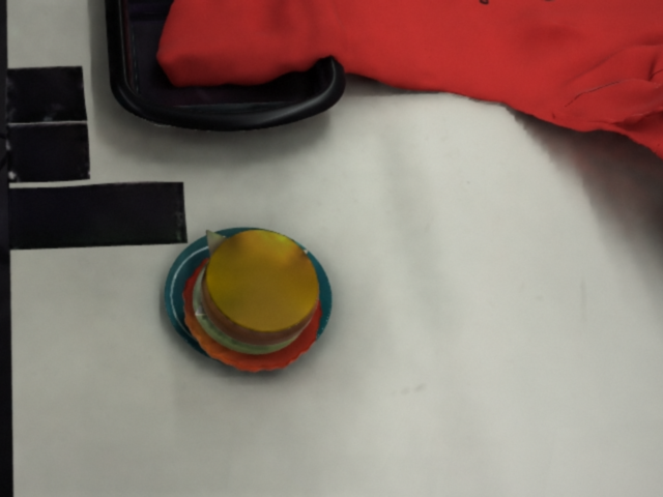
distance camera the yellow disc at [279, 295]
About 680 mm
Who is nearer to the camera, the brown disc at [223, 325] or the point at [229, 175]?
The brown disc at [223, 325]
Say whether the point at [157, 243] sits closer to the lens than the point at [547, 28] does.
Yes
